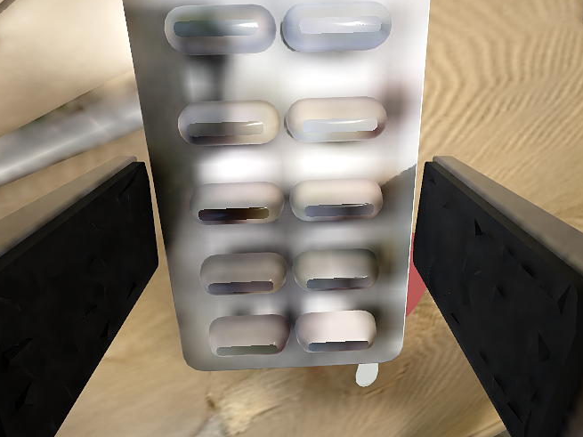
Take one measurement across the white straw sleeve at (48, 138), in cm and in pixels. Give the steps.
Real size ≈ 2.3 cm
Edges: (40, 116), (58, 162)
Size in the image = √((58 − 40)² + (162 − 116)²) = 49 px
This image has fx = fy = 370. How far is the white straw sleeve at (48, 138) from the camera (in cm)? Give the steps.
Depth = focal length × real size ÷ size in the image = 370 × 2.3 ÷ 49 = 17.4 cm
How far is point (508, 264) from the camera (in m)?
0.046
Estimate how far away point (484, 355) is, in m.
0.052
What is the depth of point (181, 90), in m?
0.071
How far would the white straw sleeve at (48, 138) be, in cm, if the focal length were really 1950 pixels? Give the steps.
Depth = focal length × real size ÷ size in the image = 1950 × 2.3 ÷ 49 = 91.5 cm
